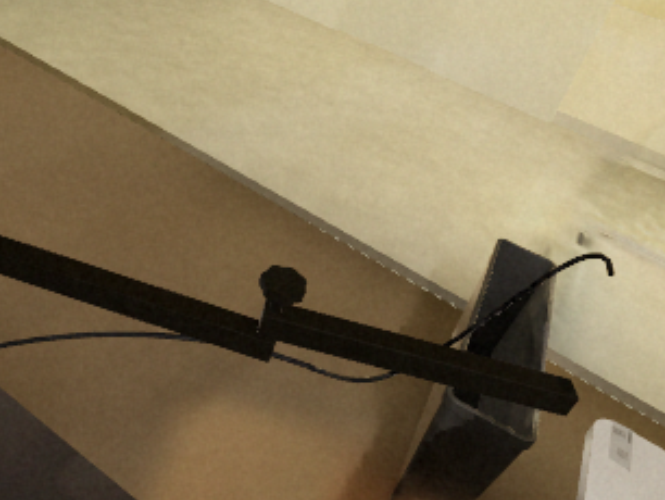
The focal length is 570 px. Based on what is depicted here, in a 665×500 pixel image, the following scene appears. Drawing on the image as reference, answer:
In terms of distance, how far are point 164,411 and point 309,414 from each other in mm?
406

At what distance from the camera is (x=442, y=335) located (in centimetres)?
209.9

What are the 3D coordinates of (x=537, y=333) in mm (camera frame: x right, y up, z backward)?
(554, -229, -1613)

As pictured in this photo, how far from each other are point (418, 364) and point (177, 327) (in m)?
0.178

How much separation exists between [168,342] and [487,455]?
0.926 metres

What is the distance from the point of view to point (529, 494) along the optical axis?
166.5 cm

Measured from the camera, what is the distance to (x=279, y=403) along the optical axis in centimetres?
163.1

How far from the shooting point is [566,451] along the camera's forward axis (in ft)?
6.043

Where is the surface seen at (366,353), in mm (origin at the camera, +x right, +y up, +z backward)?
(22, -75, -416)

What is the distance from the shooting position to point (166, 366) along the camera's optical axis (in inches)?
63.14

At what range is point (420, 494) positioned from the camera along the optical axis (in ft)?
4.732

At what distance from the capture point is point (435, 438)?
52.31 inches

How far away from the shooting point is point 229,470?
142.2 cm

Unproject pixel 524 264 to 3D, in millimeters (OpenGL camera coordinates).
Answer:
(622, -47, -1917)

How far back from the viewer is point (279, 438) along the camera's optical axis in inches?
60.71
